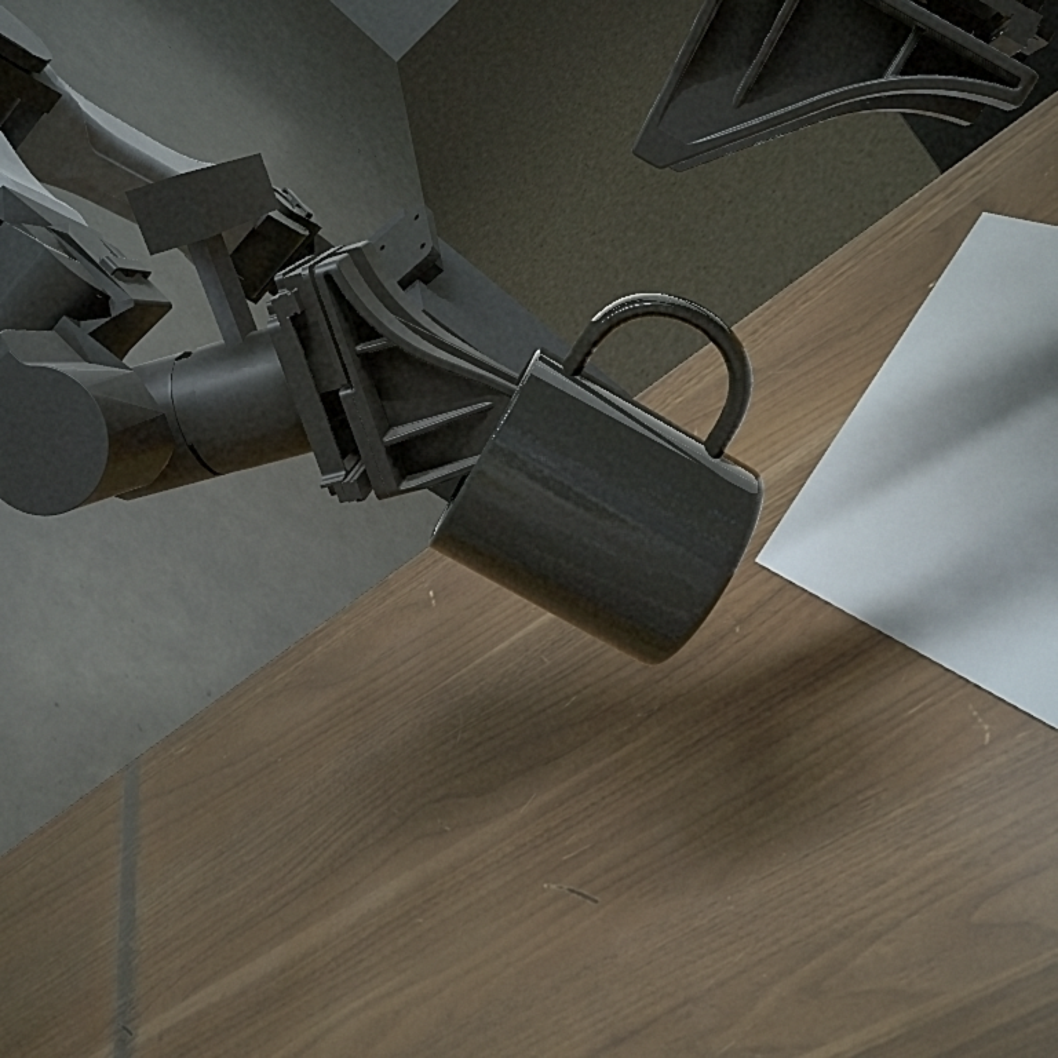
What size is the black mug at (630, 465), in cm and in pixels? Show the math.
True span ≈ 12.9 cm
Opposite edges: (550, 612), (713, 314)
Span in pixels = √((713 − 550)² + (612 − 314)²) = 340 px
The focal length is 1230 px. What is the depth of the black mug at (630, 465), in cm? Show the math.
Depth = focal length × true span ÷ span in pixels = 1230 × 12.9 ÷ 340 = 46.7 cm
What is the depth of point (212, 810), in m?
0.86
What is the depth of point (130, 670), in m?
1.33
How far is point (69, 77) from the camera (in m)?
1.91
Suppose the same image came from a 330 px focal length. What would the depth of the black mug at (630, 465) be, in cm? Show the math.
Depth = focal length × true span ÷ span in pixels = 330 × 12.9 ÷ 340 = 12.5 cm
